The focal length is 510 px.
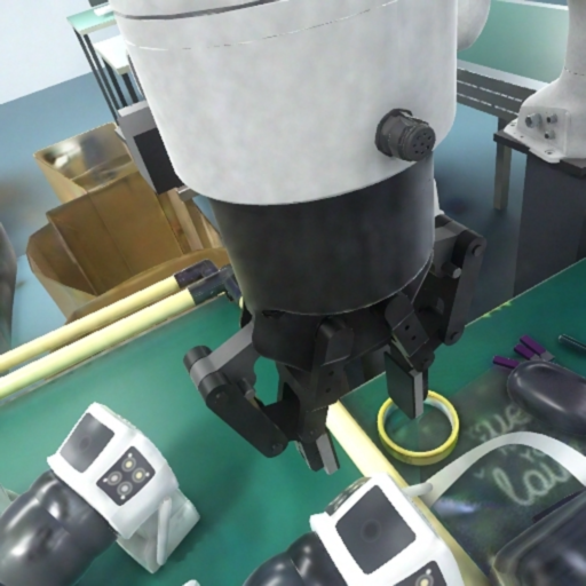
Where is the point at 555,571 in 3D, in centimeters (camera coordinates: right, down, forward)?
(15.2, 16.2, 29.6)

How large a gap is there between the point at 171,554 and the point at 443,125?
49.7cm

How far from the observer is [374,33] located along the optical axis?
0.106 meters

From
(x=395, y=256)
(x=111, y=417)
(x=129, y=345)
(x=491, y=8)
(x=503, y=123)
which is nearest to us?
(x=395, y=256)

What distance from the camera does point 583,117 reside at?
0.845m

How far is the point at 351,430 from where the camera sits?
0.519 metres

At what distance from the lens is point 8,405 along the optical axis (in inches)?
27.39

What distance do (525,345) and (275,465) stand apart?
0.339 m

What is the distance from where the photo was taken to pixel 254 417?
0.201 metres

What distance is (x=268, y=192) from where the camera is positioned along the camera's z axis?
0.128 metres

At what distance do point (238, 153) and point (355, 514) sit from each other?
28.3cm

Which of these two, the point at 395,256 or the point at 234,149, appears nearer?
the point at 234,149

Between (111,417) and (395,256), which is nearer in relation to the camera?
(395,256)

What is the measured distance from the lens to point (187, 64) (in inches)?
4.39

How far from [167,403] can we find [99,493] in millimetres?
237

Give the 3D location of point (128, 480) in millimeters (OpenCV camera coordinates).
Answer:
(-133, 152, 415)

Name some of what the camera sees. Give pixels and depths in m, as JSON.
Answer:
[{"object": "black computer mouse", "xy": [536, 383], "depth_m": 0.548}, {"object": "yellow tape roll", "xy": [441, 403], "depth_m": 0.582}]

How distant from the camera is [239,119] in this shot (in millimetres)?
116
